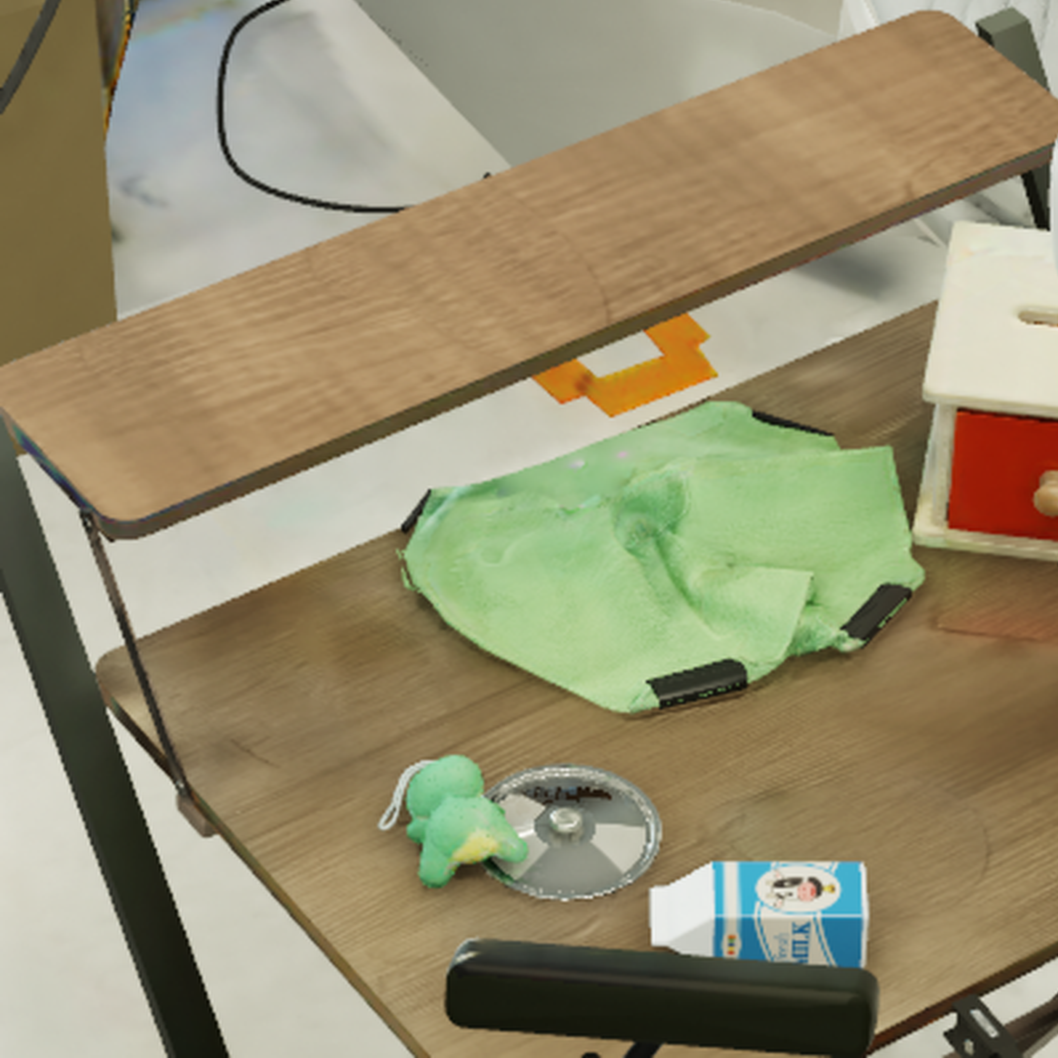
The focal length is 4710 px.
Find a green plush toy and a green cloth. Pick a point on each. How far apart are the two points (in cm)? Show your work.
Green plush toy: pixel (447, 817), depth ≈ 234.7 cm
Green cloth: pixel (631, 612), depth ≈ 250.0 cm
Difference across the image ≈ 13.0 cm
Depth difference = 250.0 - 234.7 = 15.3 cm
Distance = √(difference across the image² + depth difference²) = √(13.0² + 15.3²) = 20.1 cm
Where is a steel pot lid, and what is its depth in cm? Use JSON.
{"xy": [564, 809], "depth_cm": 238.4}
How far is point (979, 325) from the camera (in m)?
2.55
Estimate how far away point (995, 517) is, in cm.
256.2
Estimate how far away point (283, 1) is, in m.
4.12
